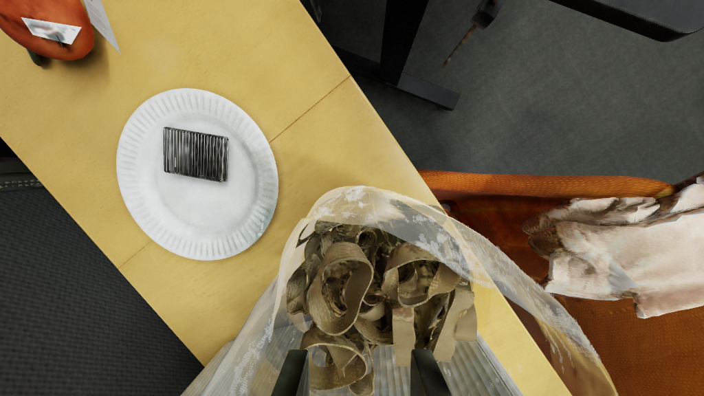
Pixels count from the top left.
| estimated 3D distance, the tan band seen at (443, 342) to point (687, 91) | 154.6 cm |
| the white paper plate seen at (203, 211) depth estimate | 31.0 cm |
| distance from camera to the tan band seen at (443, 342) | 13.3 cm |
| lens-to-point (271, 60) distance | 26.8 cm |
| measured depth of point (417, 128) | 96.8 cm |
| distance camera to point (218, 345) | 34.9 cm |
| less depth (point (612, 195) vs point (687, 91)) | Point (612, 195) |
